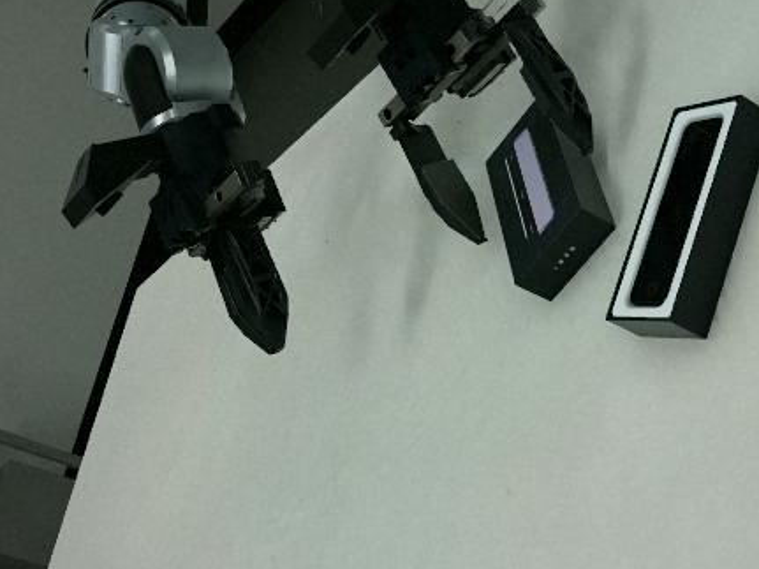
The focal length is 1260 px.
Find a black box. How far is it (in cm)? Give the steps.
Pixel: (738, 180)
Opposite edges: (652, 338), (732, 95)
Span in the image = sqrt((732 - 652)^2 + (338 - 95)^2) = 256 px
Actual span: about 10.9 cm
Depth = focal length * actual span / span in the image = 1260 * 10.9 / 256 = 53.6 cm
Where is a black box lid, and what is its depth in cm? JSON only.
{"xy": [555, 226], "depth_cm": 61.3}
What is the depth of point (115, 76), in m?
0.748
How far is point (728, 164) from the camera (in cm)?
52.9
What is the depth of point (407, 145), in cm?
69.3
